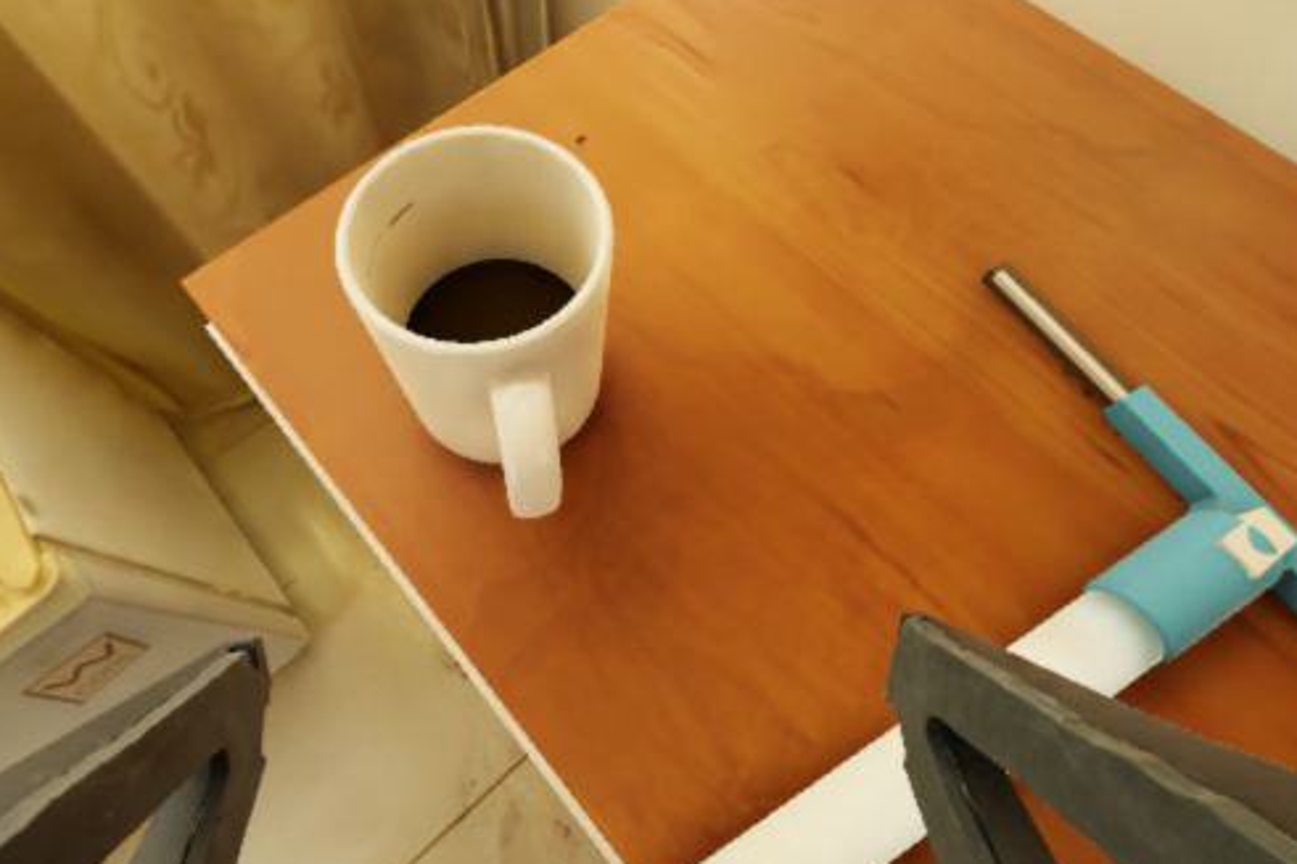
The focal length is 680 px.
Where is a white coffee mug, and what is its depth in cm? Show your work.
Pixel: (466, 233)
Endpoints: (454, 451), (485, 127)
Apparent size = √((485 − 454)² + (451 − 127)²) = 325 px
Physical size ≈ 11.5 cm
Depth = focal length × physical size / apparent size = 680 × 11.5 / 325 = 24.1 cm
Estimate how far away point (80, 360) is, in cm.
83.3
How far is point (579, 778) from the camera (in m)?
0.232
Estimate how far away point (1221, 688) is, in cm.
24.1
